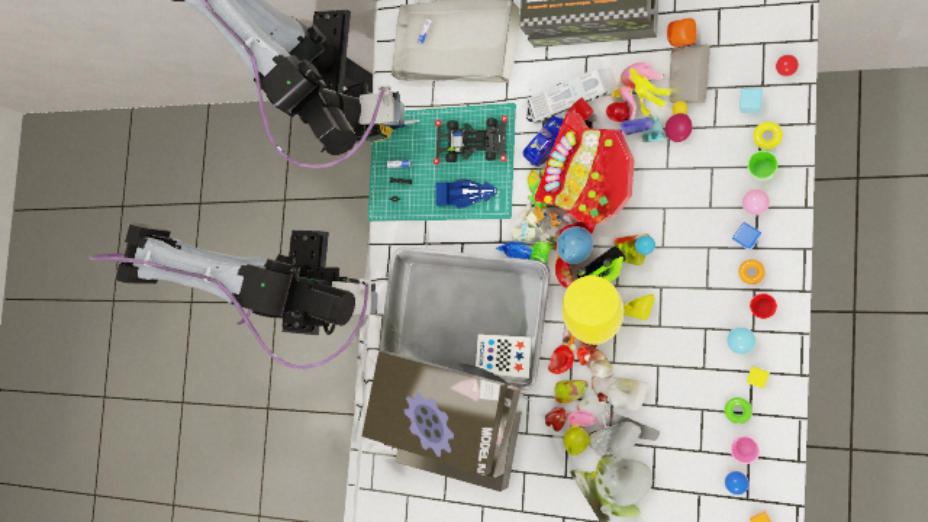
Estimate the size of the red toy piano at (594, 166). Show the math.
Physical size ≈ 15.9 cm
Edges: (575, 217), (608, 129)
Size in the image = sqrt((608 - 575)^2 + (217 - 129)^2) = 94 px
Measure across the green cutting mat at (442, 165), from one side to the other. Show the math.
Physical size ≈ 22.1 cm
Edges: (441, 107), (443, 220)
Size in the image = sqrt((443 - 441)^2 + (220 - 107)^2) = 113 px
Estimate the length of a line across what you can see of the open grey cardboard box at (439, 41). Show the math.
Physical size ≈ 24.8 cm
Edges: (394, 41), (517, 41)
Size in the image = 517 - 394 = 123 px
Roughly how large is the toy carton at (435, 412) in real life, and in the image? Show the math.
Physical size ≈ 23.4 cm
Edges: (369, 395), (498, 430)
Size in the image = sqrt((498 - 369)^2 + (430 - 395)^2) = 134 px
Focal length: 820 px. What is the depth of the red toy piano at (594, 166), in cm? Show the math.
Depth = focal length * physical size / size in the image = 820 * 15.9 / 94 = 138.7 cm
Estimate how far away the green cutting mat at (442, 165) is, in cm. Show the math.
Depth = focal length * physical size / size in the image = 820 * 22.1 / 113 = 160.4 cm
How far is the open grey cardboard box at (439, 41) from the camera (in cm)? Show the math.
Depth = focal length * physical size / size in the image = 820 * 24.8 / 123 = 165.3 cm
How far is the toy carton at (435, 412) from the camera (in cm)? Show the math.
Depth = focal length * physical size / size in the image = 820 * 23.4 / 134 = 143.2 cm
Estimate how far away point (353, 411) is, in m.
2.458
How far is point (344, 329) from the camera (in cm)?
249.5
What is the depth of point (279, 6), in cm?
185.4
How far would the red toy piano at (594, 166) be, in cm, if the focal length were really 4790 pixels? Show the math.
Depth = focal length * physical size / size in the image = 4790 * 15.9 / 94 = 810.2 cm
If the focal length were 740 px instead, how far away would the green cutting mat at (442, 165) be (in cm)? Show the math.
Depth = focal length * physical size / size in the image = 740 * 22.1 / 113 = 144.7 cm
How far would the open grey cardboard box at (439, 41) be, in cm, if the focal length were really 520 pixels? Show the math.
Depth = focal length * physical size / size in the image = 520 * 24.8 / 123 = 104.8 cm
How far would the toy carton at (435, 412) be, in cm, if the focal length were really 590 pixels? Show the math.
Depth = focal length * physical size / size in the image = 590 * 23.4 / 134 = 103.0 cm
